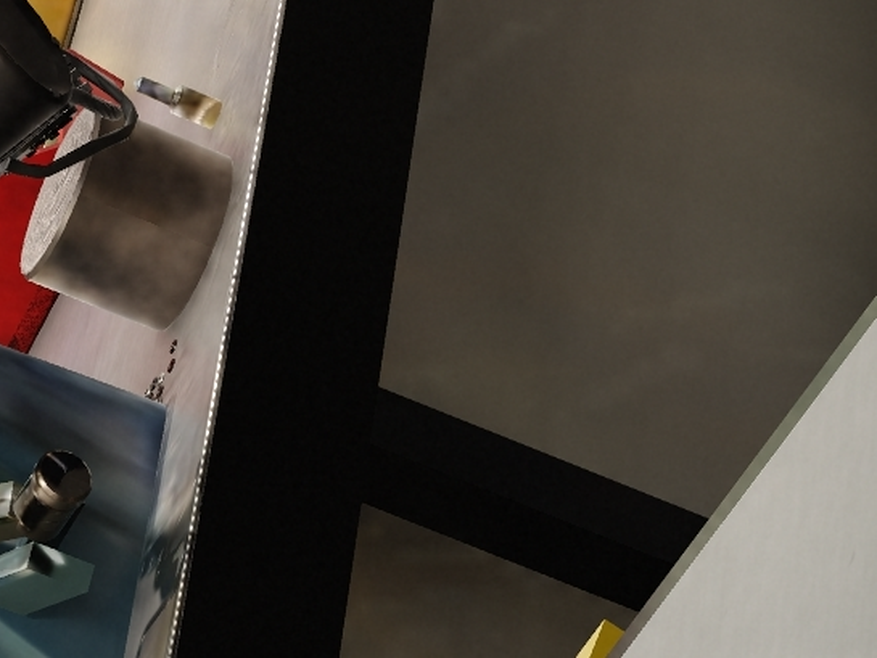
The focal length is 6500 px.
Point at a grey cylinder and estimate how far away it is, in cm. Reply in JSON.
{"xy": [134, 256], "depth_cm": 308.5}
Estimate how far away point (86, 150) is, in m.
2.792
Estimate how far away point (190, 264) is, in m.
3.088
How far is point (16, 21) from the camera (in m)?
2.770
